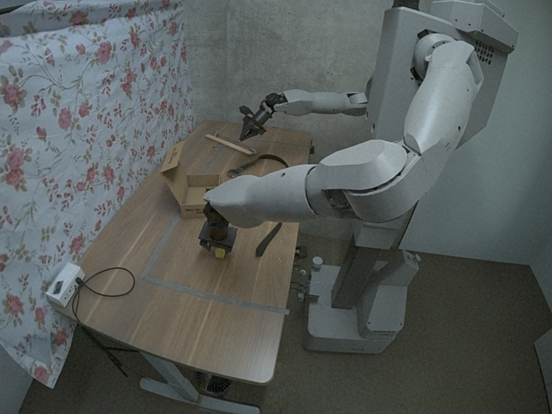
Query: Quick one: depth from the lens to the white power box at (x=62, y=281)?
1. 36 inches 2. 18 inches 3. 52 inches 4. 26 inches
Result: 4. 26 inches
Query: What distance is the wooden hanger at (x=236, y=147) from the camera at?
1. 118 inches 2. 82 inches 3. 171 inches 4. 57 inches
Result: 4. 57 inches
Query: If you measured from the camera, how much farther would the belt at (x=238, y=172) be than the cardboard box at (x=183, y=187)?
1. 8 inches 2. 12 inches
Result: 1. 8 inches
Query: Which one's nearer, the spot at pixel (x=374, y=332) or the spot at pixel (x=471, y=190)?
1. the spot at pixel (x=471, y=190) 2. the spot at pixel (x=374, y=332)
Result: 2. the spot at pixel (x=374, y=332)
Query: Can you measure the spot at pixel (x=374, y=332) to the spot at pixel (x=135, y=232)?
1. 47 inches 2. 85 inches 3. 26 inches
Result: 1. 47 inches
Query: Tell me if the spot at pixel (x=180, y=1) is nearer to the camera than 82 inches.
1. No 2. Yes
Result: 2. Yes
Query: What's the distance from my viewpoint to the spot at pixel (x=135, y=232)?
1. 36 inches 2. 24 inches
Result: 1. 36 inches
